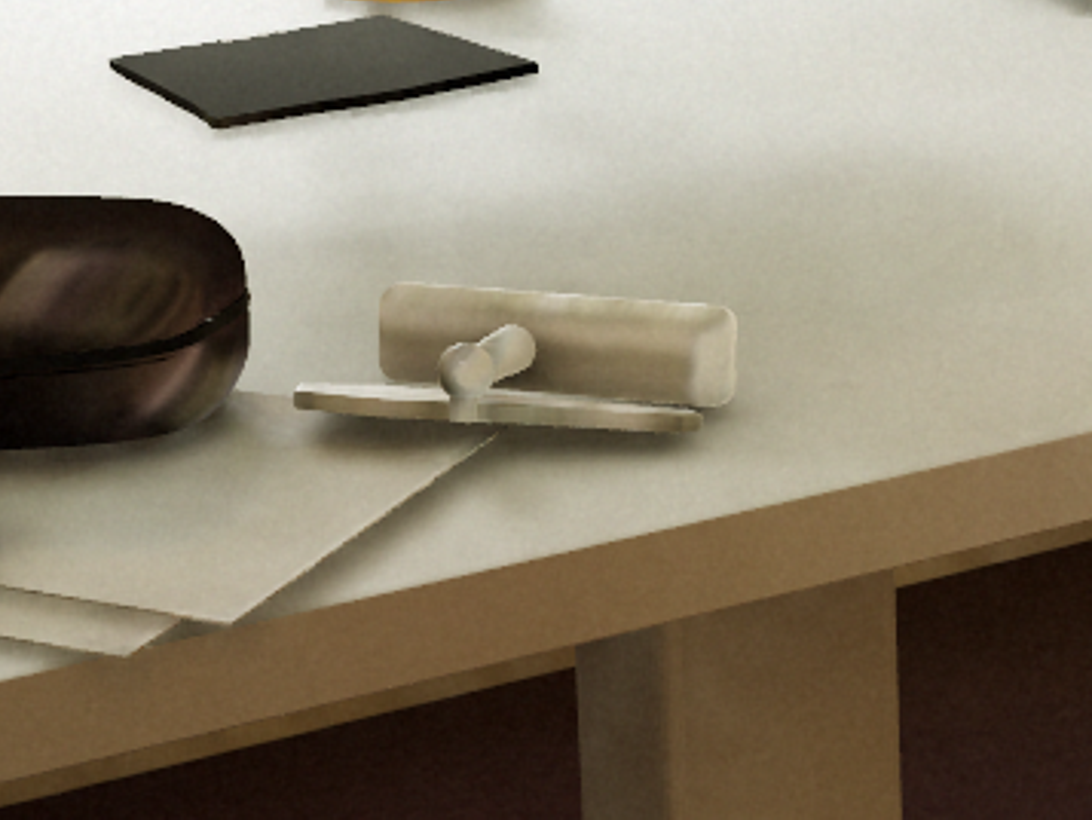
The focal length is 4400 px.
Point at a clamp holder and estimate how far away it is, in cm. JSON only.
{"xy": [509, 344], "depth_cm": 95.5}
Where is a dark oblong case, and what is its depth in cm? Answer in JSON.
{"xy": [99, 338], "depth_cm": 92.9}
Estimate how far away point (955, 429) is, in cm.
95.2
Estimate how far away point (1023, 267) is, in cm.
108.1
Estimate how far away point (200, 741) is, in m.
2.81
